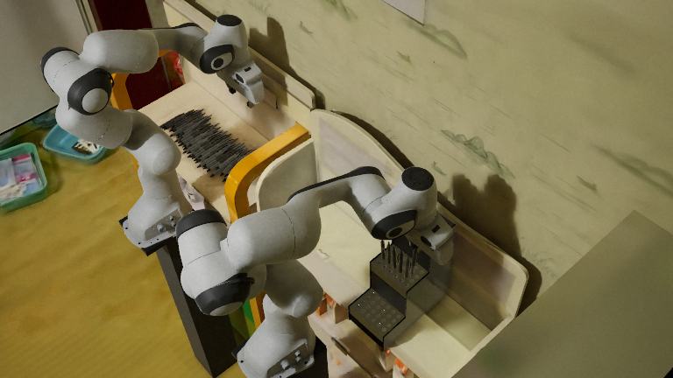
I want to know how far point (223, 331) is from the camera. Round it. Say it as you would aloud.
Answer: two hundred seventy-nine centimetres
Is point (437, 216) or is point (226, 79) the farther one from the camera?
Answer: point (226, 79)
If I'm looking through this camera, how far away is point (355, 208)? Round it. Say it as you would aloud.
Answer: one hundred fifty-six centimetres
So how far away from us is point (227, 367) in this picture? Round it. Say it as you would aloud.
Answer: two hundred ninety-seven centimetres
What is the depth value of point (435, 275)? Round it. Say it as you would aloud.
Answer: one hundred ninety-two centimetres
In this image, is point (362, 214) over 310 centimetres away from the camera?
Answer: no
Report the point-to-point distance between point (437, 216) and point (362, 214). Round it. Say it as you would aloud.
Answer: nineteen centimetres
